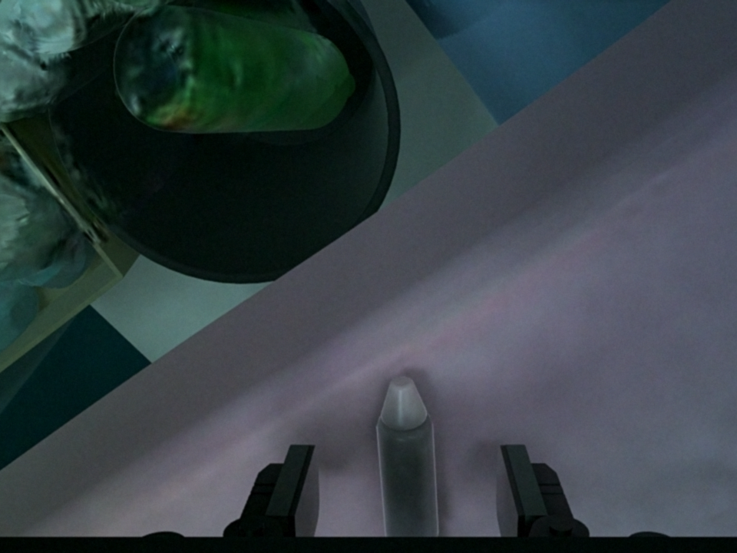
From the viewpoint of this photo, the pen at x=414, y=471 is 21 cm away.
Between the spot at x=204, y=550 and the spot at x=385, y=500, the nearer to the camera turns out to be the spot at x=204, y=550.
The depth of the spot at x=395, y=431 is 20 cm.
